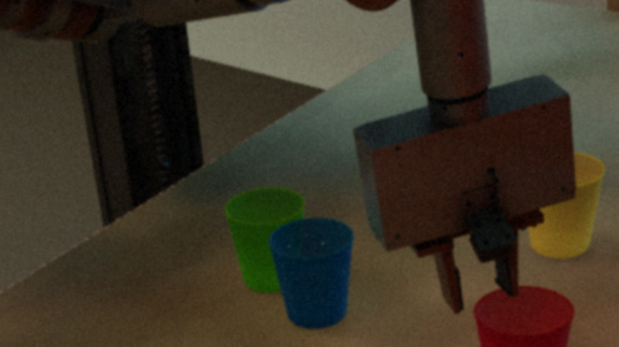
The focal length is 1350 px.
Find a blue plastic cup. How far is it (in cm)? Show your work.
Location: (302, 275)
Edge pixels: (311, 217), (311, 328)
Size in the image = 328 − 217 = 111 px
True size ≈ 10.2 cm
Distance from the camera = focal length × true size / size in the image = 1350 × 10.2 / 111 = 124.1 cm
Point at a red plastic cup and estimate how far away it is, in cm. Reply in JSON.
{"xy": [531, 327], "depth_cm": 108.9}
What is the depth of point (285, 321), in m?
1.236
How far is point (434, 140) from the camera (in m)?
0.933
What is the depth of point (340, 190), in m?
1.448
